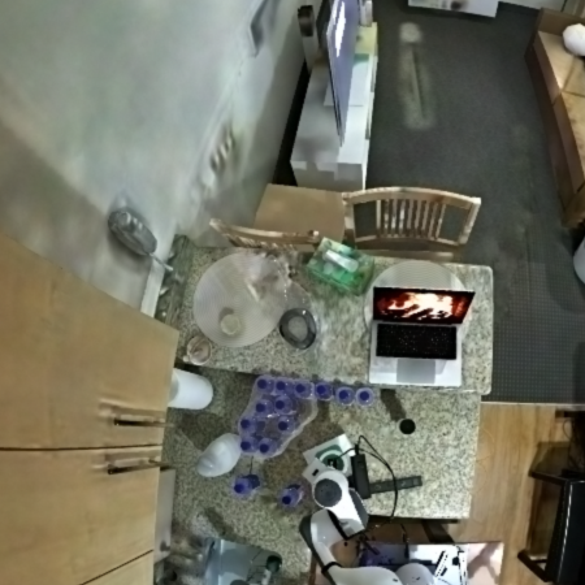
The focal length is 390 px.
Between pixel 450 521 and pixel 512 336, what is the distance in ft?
3.848

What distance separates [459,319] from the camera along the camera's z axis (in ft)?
3.981

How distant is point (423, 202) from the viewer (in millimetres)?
2483

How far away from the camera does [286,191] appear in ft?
6.253

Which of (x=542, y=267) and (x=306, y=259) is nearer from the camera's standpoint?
(x=306, y=259)

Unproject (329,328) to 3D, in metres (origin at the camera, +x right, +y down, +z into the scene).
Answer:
(0.128, 0.124, 1.345)

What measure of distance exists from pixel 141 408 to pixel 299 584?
99.3 centimetres

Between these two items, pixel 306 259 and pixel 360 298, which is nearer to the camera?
pixel 360 298

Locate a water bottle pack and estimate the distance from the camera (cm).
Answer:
[272, 430], 121.0 cm

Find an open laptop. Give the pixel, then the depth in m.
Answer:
(423, 316), 1.236 m

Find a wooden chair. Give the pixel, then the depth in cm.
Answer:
(394, 191), 133.6 cm

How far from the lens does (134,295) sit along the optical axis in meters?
1.255

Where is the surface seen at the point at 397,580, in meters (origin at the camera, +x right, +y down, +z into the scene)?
(0.201, 0.608, 0.640)

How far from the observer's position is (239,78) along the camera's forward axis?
184.2cm

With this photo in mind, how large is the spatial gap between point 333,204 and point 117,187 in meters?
1.043

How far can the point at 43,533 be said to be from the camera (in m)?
0.455

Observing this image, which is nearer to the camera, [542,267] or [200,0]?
[200,0]

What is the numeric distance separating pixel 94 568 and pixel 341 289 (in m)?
1.139

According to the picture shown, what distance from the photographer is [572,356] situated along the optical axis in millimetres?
1958

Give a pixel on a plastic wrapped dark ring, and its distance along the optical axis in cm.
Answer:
(285,316), 134.9 cm

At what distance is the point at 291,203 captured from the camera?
6.159 ft
